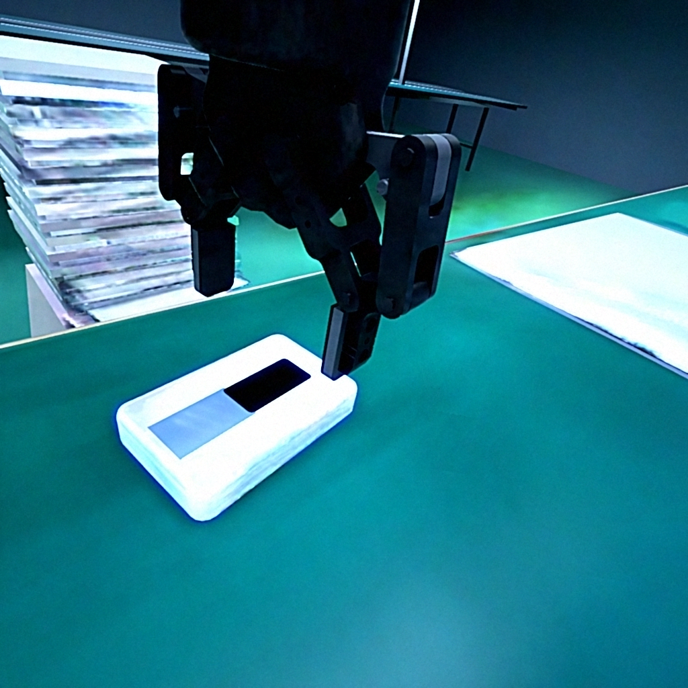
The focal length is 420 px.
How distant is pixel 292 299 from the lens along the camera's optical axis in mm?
343

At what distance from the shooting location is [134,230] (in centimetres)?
100.0

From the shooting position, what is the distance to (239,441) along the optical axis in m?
0.192

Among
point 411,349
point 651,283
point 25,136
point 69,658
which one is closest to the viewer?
point 69,658

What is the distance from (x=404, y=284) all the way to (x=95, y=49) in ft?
4.356

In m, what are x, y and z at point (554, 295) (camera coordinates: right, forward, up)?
(0.214, 0.431, 0.049)

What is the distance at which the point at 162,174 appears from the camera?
20.8 centimetres

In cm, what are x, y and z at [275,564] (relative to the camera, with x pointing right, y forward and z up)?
(-2.7, 16.9, -8.8)

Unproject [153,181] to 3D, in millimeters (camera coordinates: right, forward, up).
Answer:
(-436, 973, 373)

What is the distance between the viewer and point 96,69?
2.579 feet

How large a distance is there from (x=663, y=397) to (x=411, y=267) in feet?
0.935

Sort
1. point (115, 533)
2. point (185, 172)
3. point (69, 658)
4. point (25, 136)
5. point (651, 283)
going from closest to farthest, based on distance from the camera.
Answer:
1. point (69, 658)
2. point (115, 533)
3. point (651, 283)
4. point (25, 136)
5. point (185, 172)

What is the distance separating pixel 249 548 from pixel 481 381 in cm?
18.9

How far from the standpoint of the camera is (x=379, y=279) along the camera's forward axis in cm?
14.9

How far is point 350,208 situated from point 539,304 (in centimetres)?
30.7

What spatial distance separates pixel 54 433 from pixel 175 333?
0.317 ft

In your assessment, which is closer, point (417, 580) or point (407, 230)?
point (407, 230)

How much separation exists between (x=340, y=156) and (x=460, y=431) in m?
0.172

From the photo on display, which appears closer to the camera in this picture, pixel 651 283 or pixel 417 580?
pixel 417 580

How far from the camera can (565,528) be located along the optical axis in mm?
206

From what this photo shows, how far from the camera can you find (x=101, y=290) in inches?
40.36

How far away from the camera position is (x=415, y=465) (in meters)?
0.222

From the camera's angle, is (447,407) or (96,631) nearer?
(96,631)
